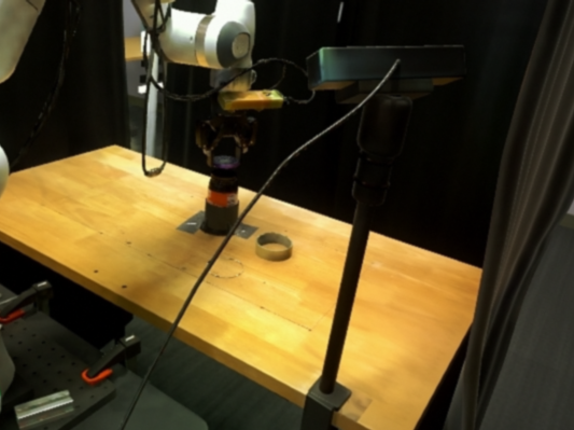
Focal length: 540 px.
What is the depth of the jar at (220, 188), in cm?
122.4
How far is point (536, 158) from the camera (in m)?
0.753
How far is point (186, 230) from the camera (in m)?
1.258
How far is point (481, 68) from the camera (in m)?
1.296
